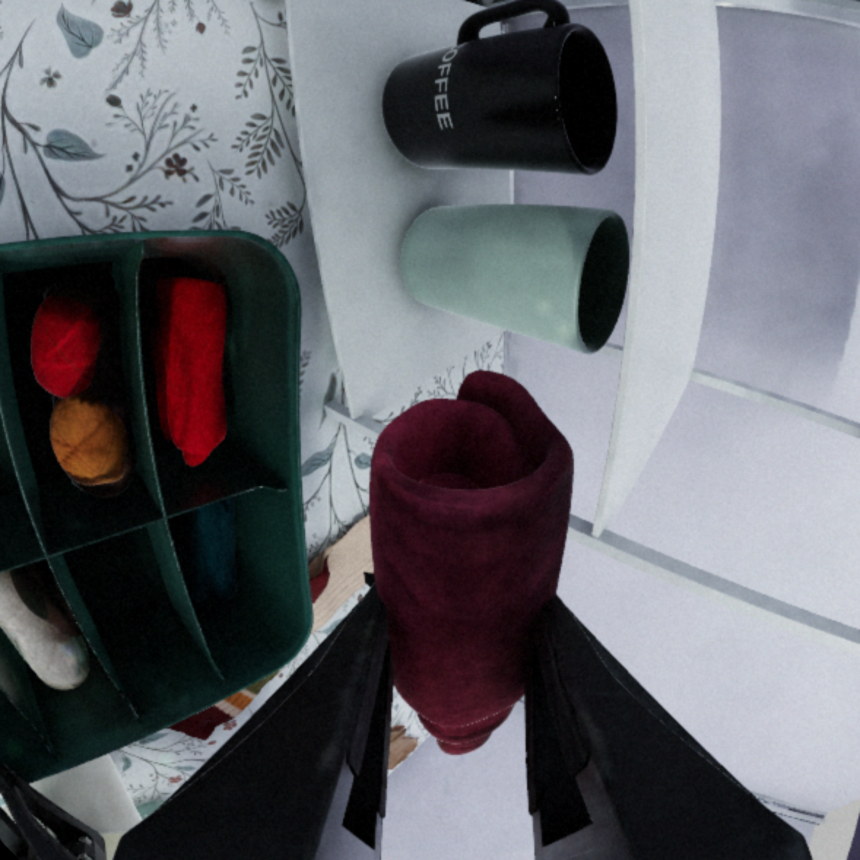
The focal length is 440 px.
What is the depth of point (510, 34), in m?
0.165
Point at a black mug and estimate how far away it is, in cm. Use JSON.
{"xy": [551, 121], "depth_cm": 16.5}
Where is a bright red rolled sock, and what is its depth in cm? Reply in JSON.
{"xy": [202, 320], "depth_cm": 17.1}
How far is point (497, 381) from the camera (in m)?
0.105
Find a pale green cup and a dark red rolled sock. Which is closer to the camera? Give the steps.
Pale green cup: at (453, 247), depth ≈ 23.8 cm
Dark red rolled sock: at (444, 503), depth ≈ 6.3 cm
Depths: 6.3 < 23.8
Answer: dark red rolled sock
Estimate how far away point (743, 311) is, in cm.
33.5
